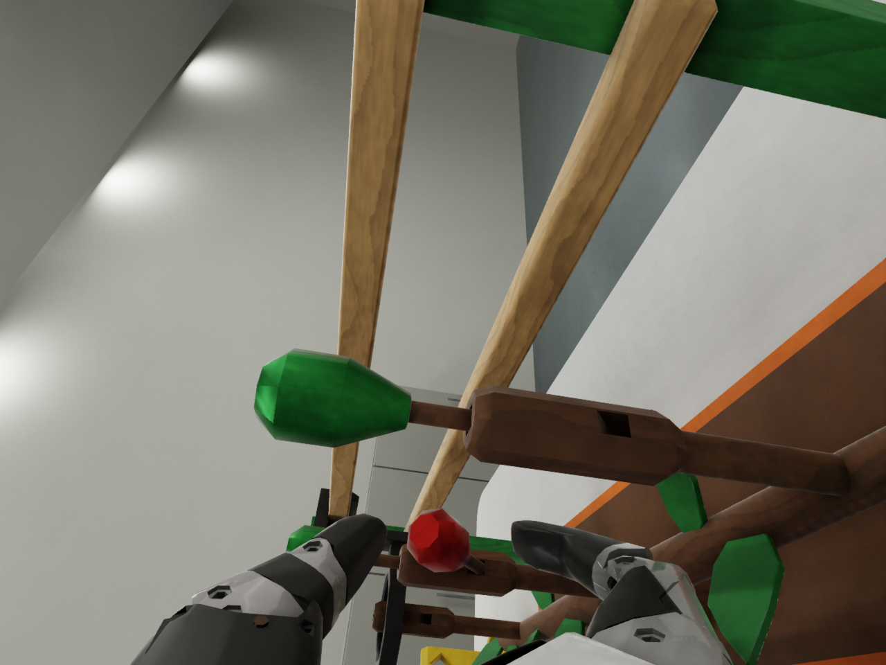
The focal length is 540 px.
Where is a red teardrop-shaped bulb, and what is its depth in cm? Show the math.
Location: (441, 553)
Edge pixels: (445, 572), (448, 513)
Size in the image = √((448 - 445)² + (572 - 513)²) = 59 px
True size ≈ 1.7 cm
Distance from the camera = focal length · true size / size in the image = 540 · 1.7 / 59 = 15.6 cm
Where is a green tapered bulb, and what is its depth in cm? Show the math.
Location: (342, 395)
Edge pixels: (256, 389), (471, 420)
Size in the image = √((471 - 256)² + (420 - 389)²) = 217 px
True size ≈ 3.7 cm
Distance from the camera = focal length · true size / size in the image = 540 · 3.7 / 217 = 9.2 cm
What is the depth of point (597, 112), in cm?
9.3
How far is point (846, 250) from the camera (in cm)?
20.6
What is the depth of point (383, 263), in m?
0.125
